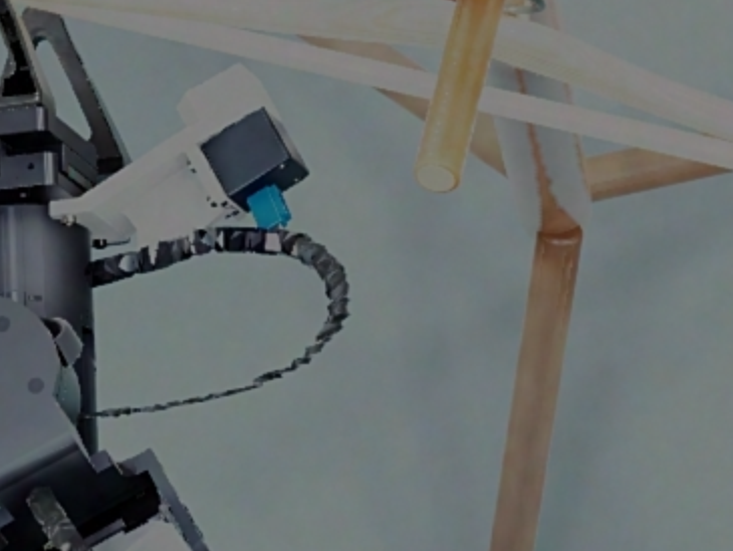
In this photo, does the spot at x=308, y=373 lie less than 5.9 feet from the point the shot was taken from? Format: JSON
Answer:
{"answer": false}
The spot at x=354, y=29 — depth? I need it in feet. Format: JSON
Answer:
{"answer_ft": 8.0}
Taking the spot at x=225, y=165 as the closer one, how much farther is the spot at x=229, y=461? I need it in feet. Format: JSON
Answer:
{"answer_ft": 2.4}
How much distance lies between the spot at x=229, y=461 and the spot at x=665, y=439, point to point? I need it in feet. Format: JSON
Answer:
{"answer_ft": 0.7}
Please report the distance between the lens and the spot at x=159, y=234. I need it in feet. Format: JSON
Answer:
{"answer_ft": 8.2}
